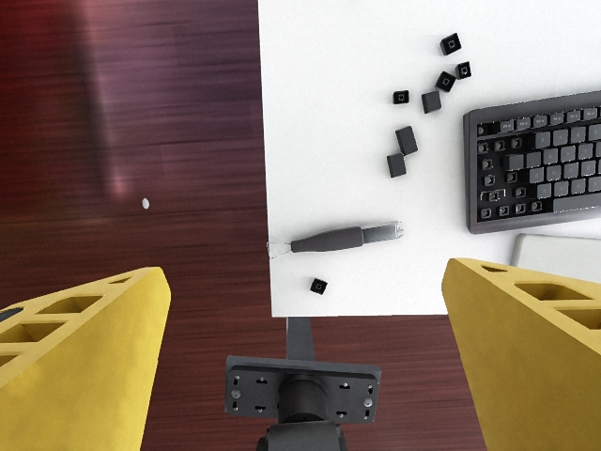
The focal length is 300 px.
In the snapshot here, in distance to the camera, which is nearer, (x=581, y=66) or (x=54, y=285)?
(x=581, y=66)

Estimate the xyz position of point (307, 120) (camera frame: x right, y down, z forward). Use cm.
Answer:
(0.7, -12.2, 34.5)

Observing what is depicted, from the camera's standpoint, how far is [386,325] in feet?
3.973

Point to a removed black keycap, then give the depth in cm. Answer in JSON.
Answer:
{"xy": [409, 147], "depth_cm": 34.8}

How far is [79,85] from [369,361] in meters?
1.500

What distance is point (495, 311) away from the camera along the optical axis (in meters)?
0.072

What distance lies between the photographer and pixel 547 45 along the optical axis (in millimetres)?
342

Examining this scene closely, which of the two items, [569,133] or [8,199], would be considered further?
[8,199]

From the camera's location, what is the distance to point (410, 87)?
344 millimetres

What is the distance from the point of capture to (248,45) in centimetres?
99.4

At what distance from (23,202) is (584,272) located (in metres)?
1.539

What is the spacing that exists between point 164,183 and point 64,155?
368 mm

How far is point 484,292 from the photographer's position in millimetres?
76

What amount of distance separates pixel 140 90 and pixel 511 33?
1.062 meters

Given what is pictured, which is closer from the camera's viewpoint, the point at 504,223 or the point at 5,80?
the point at 504,223

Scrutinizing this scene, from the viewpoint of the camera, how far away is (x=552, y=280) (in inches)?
2.87

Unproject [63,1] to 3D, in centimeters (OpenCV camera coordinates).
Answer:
(-78.2, -73.7, 93.9)

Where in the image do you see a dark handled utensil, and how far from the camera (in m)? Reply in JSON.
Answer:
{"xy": [328, 241], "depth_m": 0.353}

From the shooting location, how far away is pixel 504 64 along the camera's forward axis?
34.4cm
